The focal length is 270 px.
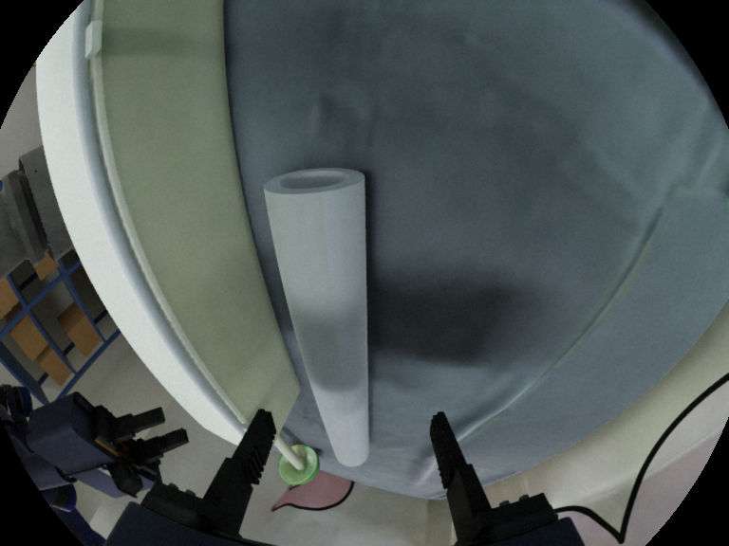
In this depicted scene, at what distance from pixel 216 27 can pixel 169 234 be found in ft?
0.342

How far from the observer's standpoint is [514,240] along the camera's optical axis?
0.360 ft

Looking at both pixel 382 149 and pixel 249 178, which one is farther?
pixel 249 178

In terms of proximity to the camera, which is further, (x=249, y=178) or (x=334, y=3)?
(x=249, y=178)

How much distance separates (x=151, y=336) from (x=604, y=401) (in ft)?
1.052

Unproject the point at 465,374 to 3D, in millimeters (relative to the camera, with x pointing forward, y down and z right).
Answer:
(169, 71, 70)

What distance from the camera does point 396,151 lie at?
104mm

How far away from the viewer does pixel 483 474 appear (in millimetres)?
284

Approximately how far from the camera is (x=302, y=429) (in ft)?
1.078

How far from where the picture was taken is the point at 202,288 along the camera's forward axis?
0.377 ft

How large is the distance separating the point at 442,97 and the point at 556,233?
0.078 m

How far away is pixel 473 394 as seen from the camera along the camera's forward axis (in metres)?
0.180

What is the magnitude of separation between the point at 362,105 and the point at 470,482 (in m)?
0.153

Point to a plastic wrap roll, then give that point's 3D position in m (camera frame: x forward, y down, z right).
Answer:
[334,348], at (0.126, 0.036, -0.014)

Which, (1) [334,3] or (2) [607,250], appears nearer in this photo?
(1) [334,3]

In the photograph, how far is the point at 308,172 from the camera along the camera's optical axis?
0.363 feet

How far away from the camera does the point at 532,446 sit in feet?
0.692

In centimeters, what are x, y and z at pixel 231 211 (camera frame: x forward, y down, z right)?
(12.8, -3.2, -7.0)
